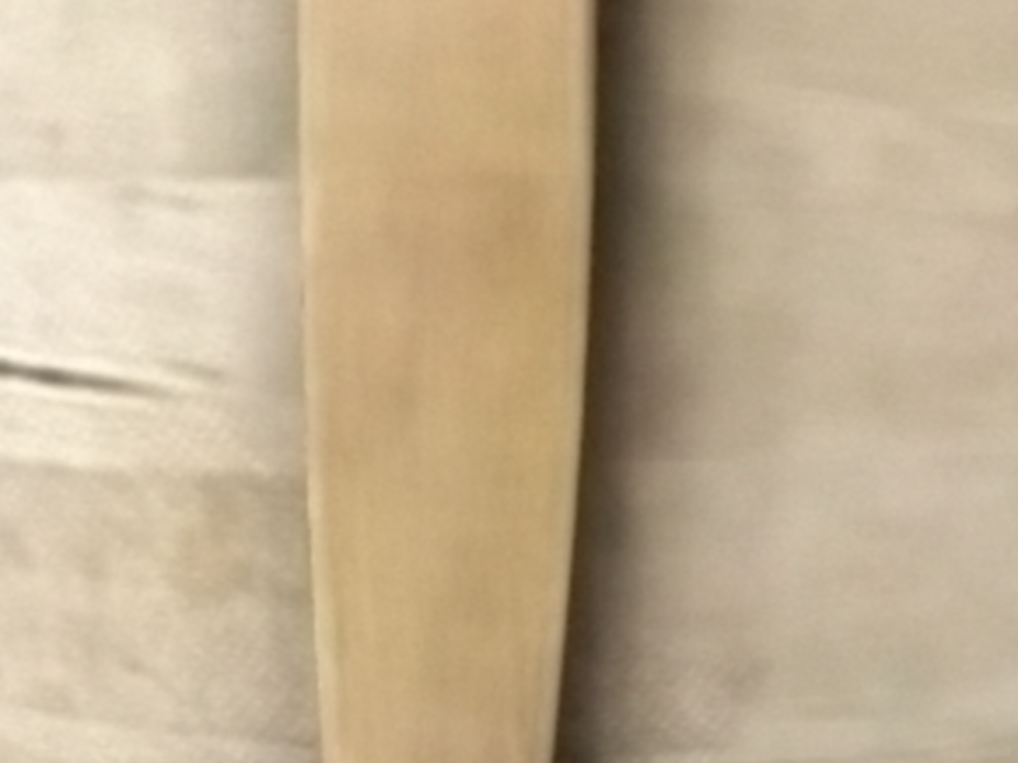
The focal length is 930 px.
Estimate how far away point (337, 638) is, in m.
0.075
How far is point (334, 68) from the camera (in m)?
0.071
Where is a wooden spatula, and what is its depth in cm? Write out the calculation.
Position in the image: (432, 386)
Opposite edges: (304, 386), (583, 387)
Span in the image = sqrt((583 - 304)**2 + (387 - 386)**2) = 279 px
Real span ~ 2.2 cm
Distance = focal length * real span / span in the image = 930 * 2.2 / 279 = 7.3 cm
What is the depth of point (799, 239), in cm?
9.8
